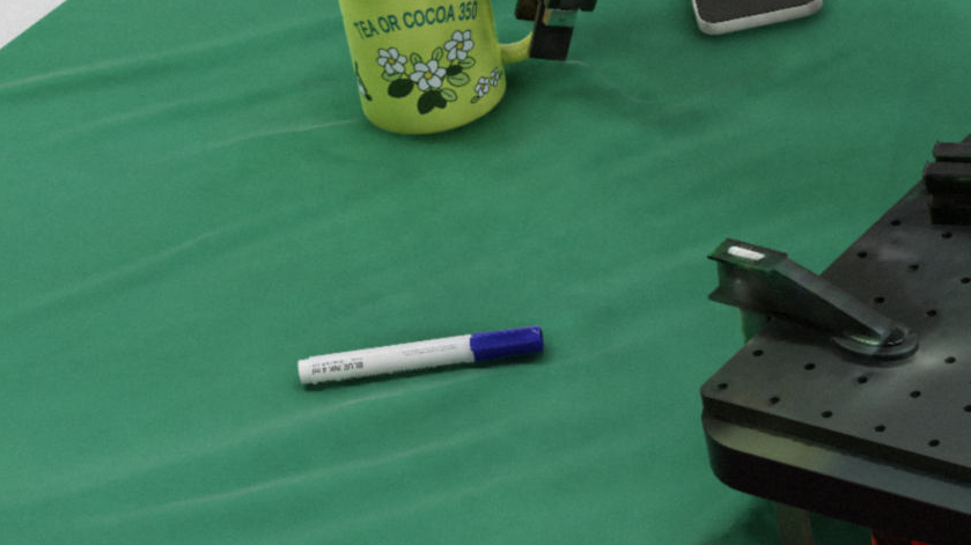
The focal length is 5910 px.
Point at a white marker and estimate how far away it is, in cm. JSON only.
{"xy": [338, 368], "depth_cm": 313.9}
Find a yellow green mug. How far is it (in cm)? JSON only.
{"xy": [441, 34], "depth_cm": 331.6}
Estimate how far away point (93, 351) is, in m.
3.222
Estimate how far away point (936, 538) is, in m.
2.727
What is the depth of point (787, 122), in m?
3.283
